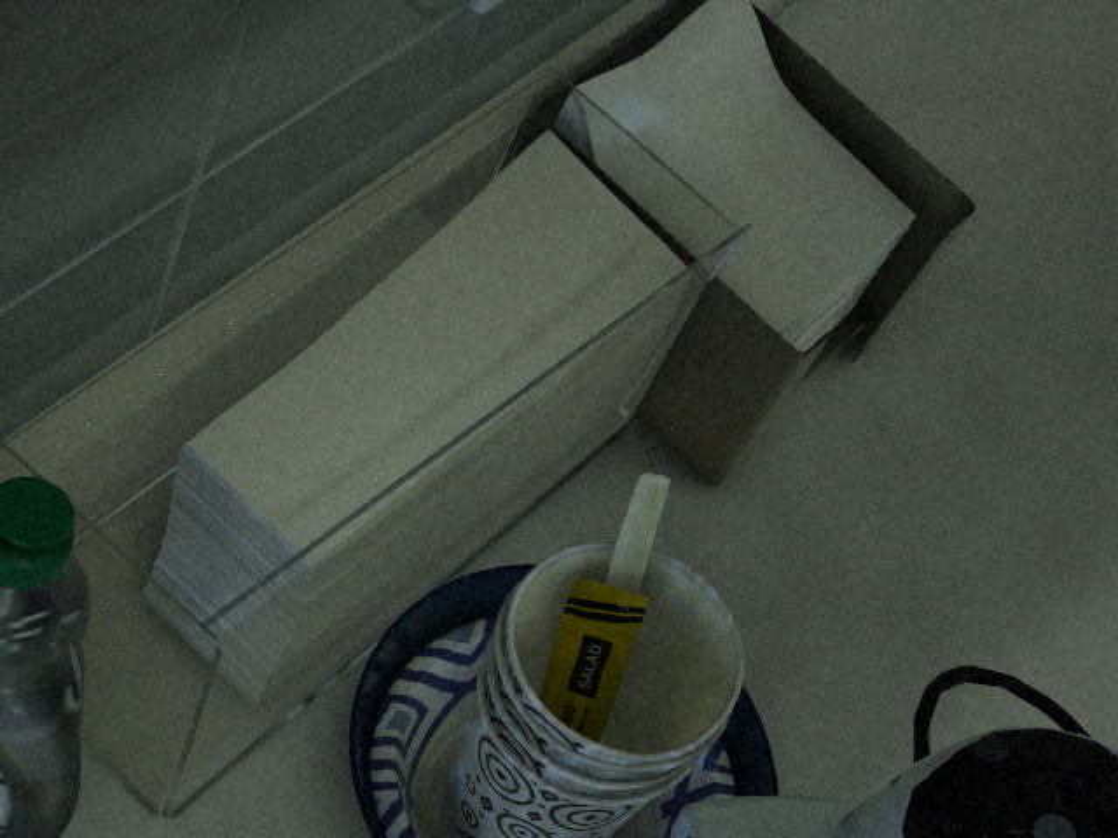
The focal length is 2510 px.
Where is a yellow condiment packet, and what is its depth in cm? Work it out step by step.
Position in the image: (605, 622)
Edges: (552, 646), (623, 669)
Apparent size = √((623 - 552)² + (669 - 646)²) = 75 px
Physical size ≈ 2.8 cm
Depth = focal length · physical size / apparent size = 2510 · 2.8 / 75 = 93.7 cm
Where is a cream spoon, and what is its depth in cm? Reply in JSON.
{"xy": [629, 559], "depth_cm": 91.4}
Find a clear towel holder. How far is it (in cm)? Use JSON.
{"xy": [168, 695], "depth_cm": 92.1}
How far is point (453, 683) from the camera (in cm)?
101.6
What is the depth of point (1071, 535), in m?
1.207
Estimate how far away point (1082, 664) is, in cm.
116.7
